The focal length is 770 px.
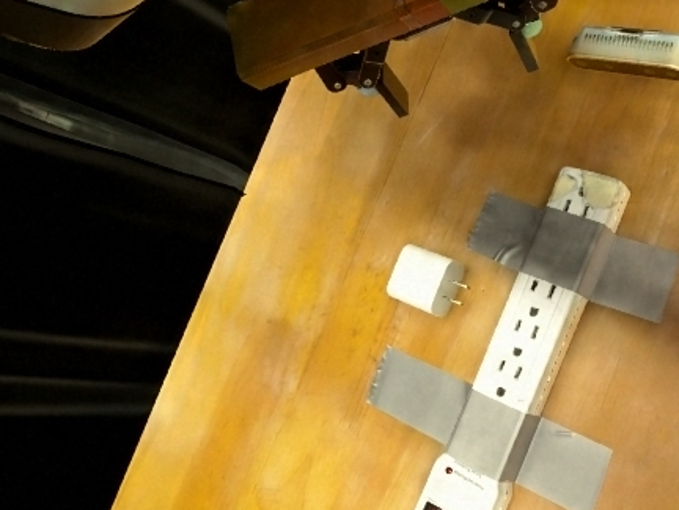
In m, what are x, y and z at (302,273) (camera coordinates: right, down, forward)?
(-0.031, 0.016, 0.656)

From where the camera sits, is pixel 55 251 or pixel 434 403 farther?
pixel 55 251

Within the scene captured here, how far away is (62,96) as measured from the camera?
58.5 cm

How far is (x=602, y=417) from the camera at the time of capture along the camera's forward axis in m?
0.48

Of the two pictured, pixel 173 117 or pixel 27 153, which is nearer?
pixel 27 153

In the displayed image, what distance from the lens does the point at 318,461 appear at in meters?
0.60

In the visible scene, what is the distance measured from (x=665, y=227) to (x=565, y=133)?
0.338ft

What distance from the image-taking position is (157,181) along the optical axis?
26.13 inches

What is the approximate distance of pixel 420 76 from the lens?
2.079ft

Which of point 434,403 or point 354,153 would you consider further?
point 354,153

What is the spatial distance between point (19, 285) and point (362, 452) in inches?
11.75

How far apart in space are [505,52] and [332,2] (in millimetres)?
281

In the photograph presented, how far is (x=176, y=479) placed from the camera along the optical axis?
684 millimetres

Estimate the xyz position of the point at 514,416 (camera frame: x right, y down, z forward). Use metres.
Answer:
(0.113, 0.104, 0.485)

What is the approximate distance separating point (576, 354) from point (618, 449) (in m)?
0.07

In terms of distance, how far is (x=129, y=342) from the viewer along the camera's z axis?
2.300ft

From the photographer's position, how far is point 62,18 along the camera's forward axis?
0.28 meters
